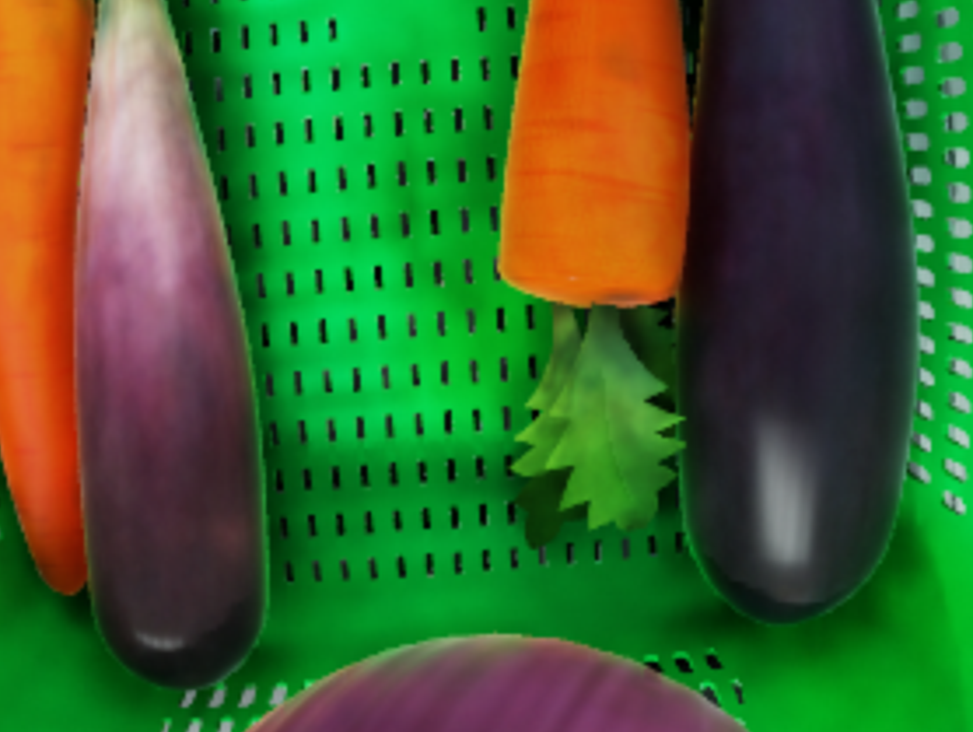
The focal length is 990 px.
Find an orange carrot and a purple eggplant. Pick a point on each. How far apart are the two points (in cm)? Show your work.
Orange carrot: pixel (593, 89), depth ≈ 18.0 cm
Purple eggplant: pixel (194, 632), depth ≈ 18.6 cm
Difference in the image plane ≈ 13.1 cm
Depth difference = 18.6 - 18.0 = 0.6 cm
Distance = √(difference in the image plane² + depth difference²) = √(13.1² + 0.6²) = 13.1 cm
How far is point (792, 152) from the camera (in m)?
0.171
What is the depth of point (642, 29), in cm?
18.1
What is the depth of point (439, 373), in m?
0.220
